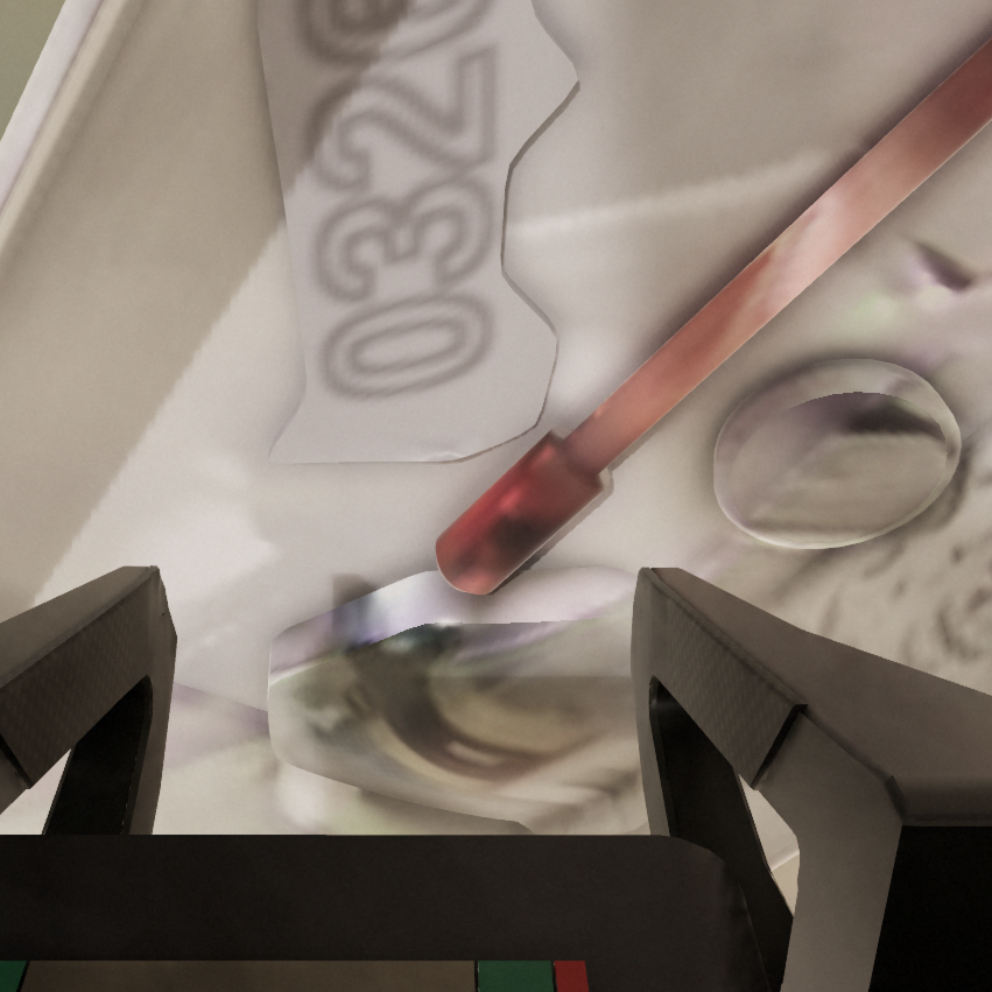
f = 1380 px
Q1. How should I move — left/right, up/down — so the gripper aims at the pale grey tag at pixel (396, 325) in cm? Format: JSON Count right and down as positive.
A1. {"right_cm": -0.2, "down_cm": -1.3}

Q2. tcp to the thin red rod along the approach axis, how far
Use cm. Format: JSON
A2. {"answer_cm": 4.9}

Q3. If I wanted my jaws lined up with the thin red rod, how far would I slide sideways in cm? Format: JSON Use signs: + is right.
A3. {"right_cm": 5.8}

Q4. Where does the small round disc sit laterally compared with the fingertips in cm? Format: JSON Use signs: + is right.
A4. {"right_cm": 6.6}

